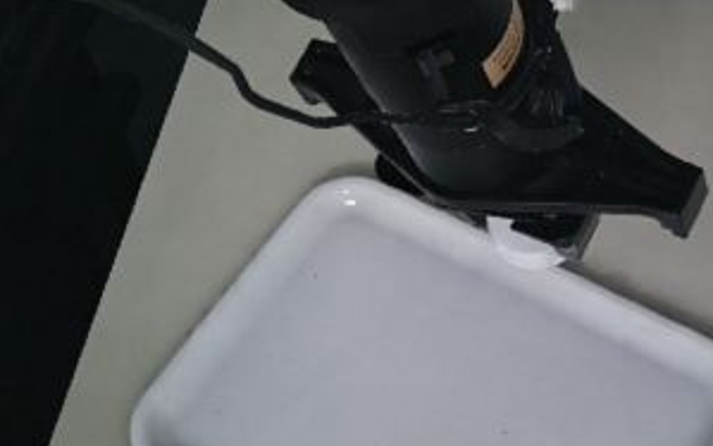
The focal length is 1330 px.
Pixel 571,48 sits seventy-seven centimetres from the camera.
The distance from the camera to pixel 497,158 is forty-five centimetres.
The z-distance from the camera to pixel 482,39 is forty centimetres.
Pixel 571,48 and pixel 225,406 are twenty-nine centimetres apart.
